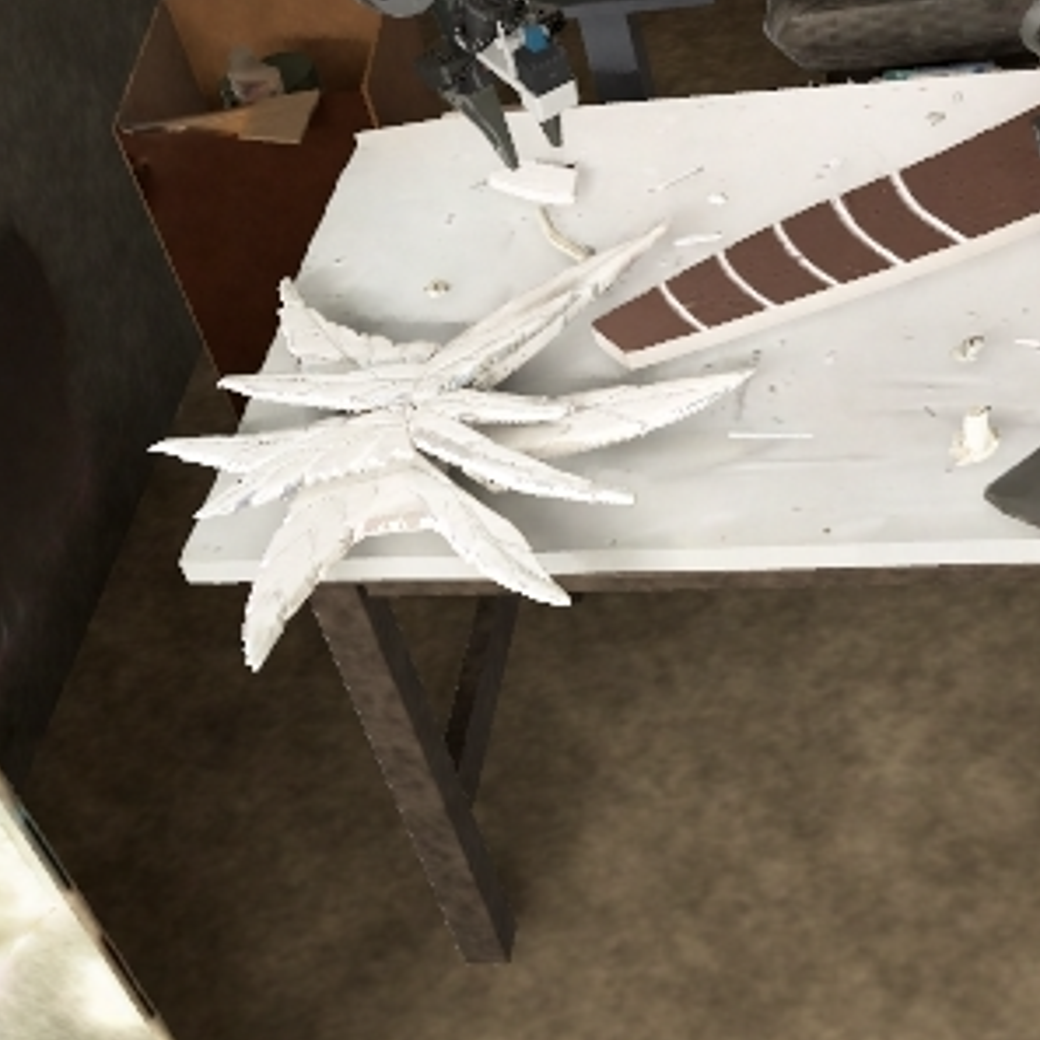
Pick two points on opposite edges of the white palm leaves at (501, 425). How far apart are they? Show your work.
Real size: about 34.2 cm
Edge pixels: (242, 478), (749, 376)
Size in pixels = sqrt((749 - 242)^2 + (478 - 376)^2) = 517 px
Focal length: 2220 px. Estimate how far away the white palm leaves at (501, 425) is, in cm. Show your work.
Depth = focal length * real size / size in pixels = 2220 * 34.2 / 517 = 146.9 cm
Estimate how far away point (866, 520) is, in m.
1.371
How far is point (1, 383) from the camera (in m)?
2.136
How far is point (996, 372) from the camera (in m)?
1.440
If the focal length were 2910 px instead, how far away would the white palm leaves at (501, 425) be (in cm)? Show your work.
Depth = focal length * real size / size in pixels = 2910 * 34.2 / 517 = 192.5 cm
